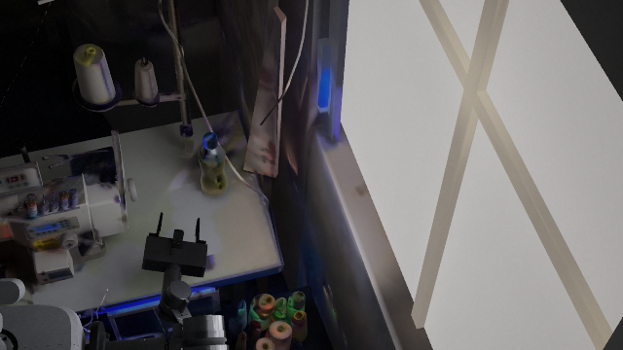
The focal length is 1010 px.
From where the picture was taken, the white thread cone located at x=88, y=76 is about 267 cm away.
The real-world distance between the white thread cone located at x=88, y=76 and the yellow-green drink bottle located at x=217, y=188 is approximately 50 cm.
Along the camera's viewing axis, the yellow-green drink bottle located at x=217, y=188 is 291 cm out.
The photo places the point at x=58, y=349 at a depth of 192 cm.
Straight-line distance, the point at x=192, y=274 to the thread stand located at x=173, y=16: 68 cm.
